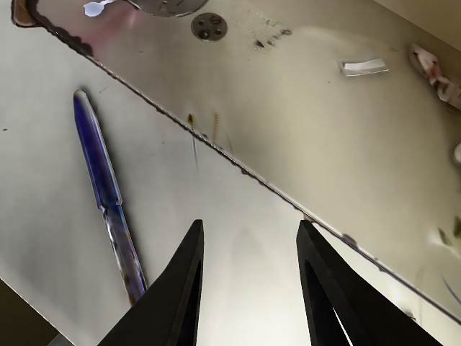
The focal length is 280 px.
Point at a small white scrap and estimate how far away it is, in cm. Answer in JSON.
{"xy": [361, 68], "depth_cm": 19.3}
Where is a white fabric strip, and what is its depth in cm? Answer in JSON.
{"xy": [94, 9], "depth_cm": 17.9}
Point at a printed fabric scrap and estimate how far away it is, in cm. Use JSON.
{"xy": [451, 92], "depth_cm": 18.7}
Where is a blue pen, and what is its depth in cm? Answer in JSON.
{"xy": [90, 143], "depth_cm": 15.4}
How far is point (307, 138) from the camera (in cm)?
17.8
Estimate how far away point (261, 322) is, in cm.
14.4
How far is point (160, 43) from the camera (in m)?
0.192
